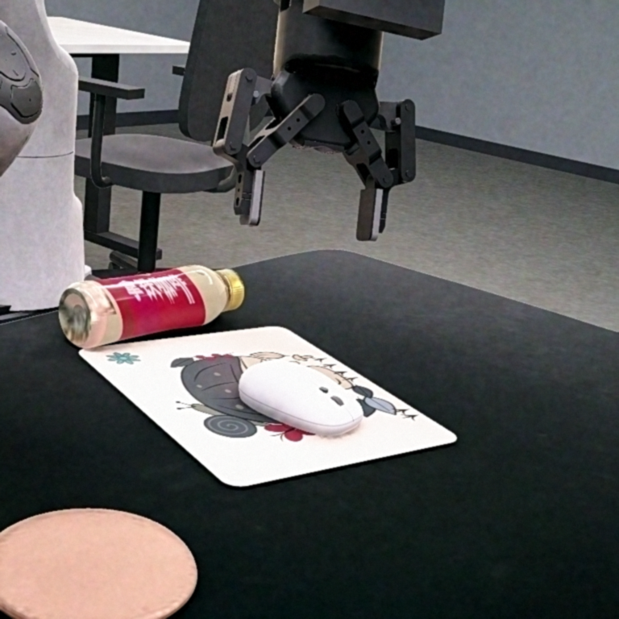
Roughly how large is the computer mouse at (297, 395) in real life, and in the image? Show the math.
True size ≈ 10.0 cm
Edge pixels: (242, 373), (361, 421)
Size in the image = √((361 - 242)² + (421 - 373)²) = 128 px
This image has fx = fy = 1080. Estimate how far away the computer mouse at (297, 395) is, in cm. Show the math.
Distance = focal length · true size / size in the image = 1080 · 10.0 / 128 = 84.4 cm
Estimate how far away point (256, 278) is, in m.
1.18
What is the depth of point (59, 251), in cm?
101.3
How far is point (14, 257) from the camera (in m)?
0.99
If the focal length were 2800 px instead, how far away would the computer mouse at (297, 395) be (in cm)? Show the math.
Distance = focal length · true size / size in the image = 2800 · 10.0 / 128 = 218.8 cm
